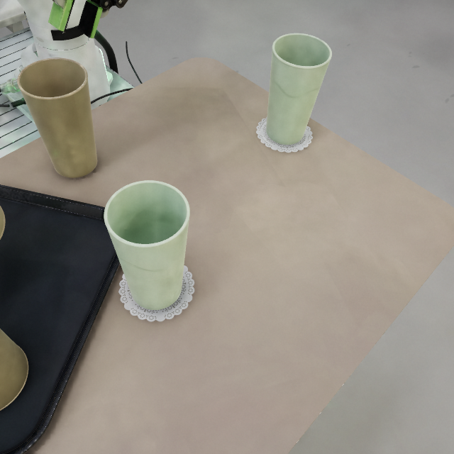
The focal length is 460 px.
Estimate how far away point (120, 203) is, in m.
0.507
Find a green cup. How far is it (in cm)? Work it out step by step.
Pixel: (152, 212)
Endpoints: (117, 256), (187, 230)
Size in pixels = √((187 - 117)² + (256 - 230)²) = 75 px
Actual size ≈ 8.2 cm
Distance from the camera = focal length · actual size / size in pixels = 460 · 8.2 / 75 = 50.3 cm
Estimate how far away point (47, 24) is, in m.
0.824
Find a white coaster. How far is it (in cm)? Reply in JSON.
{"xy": [272, 145], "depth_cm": 79.0}
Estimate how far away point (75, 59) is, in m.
0.891
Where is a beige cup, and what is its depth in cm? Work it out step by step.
Pixel: (60, 80)
Endpoints: (43, 58), (92, 170)
Size in pixels = √((92 - 43)² + (170 - 58)²) = 122 px
Actual size ≈ 17.0 cm
Distance from the camera = focal length · actual size / size in pixels = 460 · 17.0 / 122 = 64.1 cm
